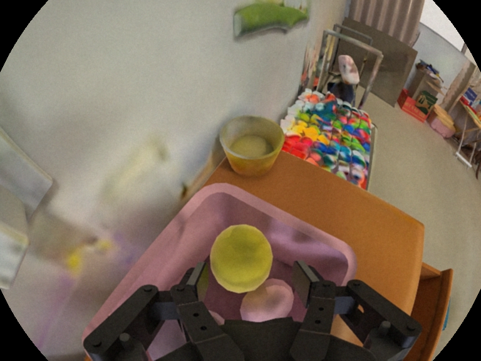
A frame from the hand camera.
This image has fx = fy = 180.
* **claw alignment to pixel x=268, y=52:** right 5cm / up 31cm
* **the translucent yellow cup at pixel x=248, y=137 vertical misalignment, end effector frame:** up 15cm
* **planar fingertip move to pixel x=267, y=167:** right 3cm / up 9cm
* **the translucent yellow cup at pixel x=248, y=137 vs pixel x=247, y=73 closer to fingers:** the translucent yellow cup at pixel x=248, y=137
